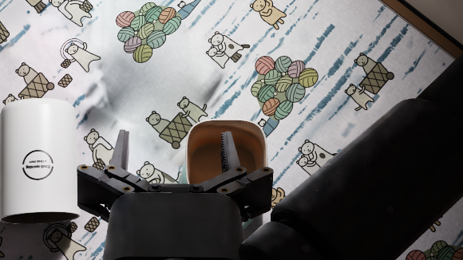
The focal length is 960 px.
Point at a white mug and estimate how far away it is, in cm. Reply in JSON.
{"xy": [40, 197], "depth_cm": 91.6}
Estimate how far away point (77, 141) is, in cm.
97.5
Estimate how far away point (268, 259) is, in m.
0.456
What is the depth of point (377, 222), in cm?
46.5
